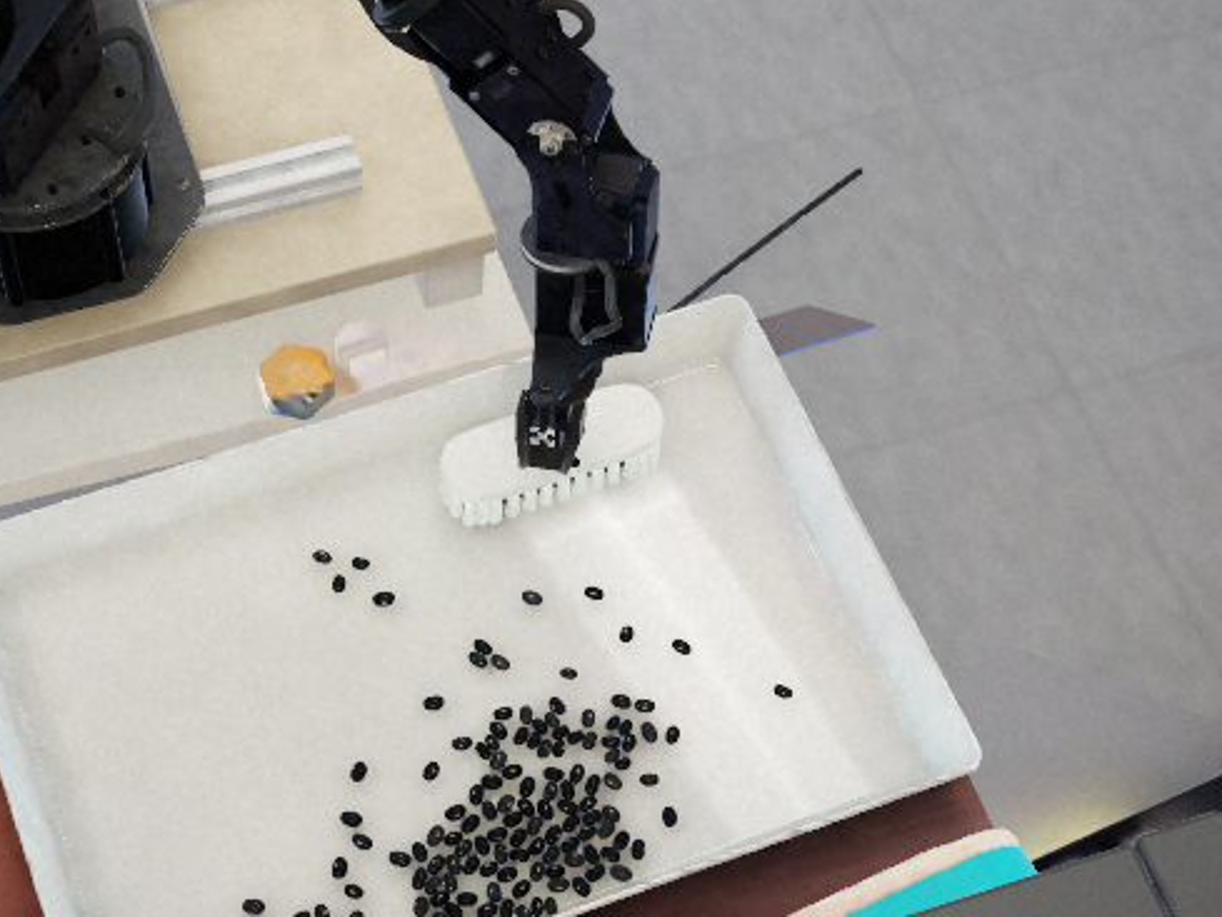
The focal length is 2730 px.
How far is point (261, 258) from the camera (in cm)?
129.4
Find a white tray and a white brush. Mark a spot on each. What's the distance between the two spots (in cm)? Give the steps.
White tray: pixel (216, 760), depth ~ 115.0 cm
White brush: pixel (493, 463), depth ~ 119.9 cm
Offset across the image ~ 17.1 cm
Depth offset = 119.9 - 115.0 = 4.9 cm
Distance = sqrt(offset across the image**2 + depth offset**2) = sqrt(17.1**2 + 4.9**2) = 17.8 cm
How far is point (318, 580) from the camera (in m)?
1.196
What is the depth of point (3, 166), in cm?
116.7
